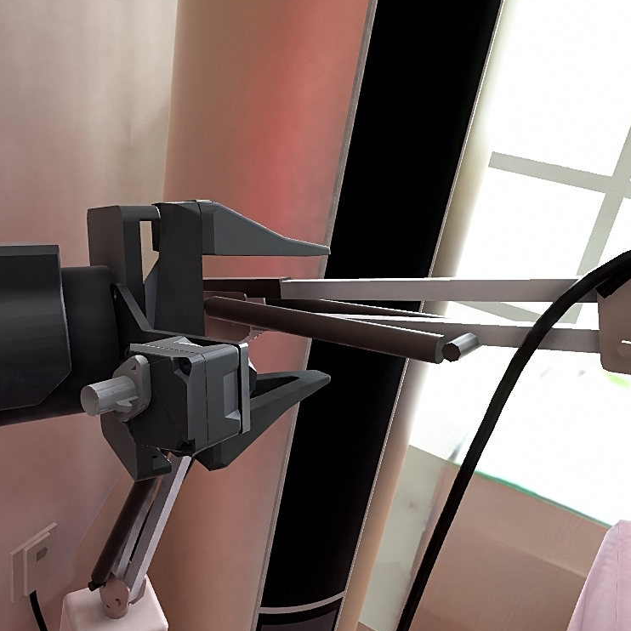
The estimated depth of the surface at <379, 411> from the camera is 624 mm.
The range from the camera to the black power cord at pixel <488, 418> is 226 mm.
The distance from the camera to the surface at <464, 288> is 238 mm.
